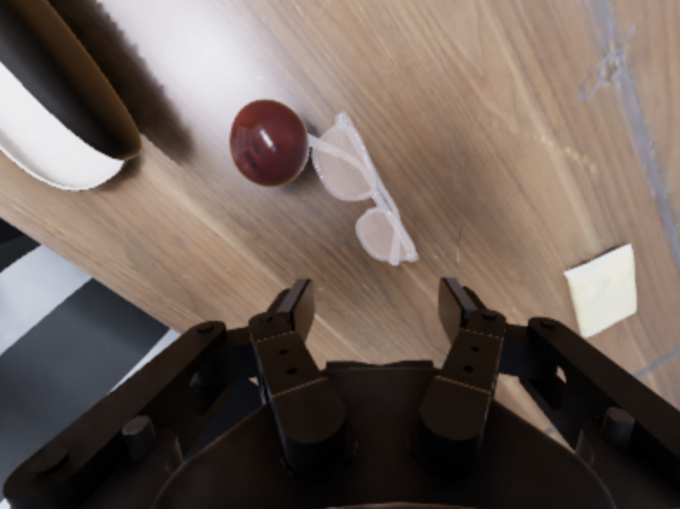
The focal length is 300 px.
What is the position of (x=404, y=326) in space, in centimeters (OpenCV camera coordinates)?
(7.7, 8.3, 33.6)

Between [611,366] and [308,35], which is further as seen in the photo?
[308,35]

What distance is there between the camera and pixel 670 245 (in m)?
0.309

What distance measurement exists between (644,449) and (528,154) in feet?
0.900

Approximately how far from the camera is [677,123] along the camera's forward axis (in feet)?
0.841

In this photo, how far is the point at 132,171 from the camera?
0.864 feet

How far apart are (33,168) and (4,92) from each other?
4.9cm

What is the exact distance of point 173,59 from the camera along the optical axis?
0.768 feet

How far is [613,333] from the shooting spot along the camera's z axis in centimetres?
35.8

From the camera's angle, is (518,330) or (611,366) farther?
(518,330)

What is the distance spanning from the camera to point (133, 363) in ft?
1.806

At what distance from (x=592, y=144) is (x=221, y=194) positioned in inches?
13.54

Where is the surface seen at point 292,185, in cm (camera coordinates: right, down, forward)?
(-3.7, -5.9, 27.1)

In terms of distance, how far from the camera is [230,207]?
0.277 metres

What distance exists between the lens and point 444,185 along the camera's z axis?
274mm

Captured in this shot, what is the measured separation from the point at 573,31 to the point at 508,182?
0.409 feet

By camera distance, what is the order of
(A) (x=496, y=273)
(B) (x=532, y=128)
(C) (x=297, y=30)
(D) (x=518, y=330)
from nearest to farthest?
(D) (x=518, y=330), (C) (x=297, y=30), (B) (x=532, y=128), (A) (x=496, y=273)
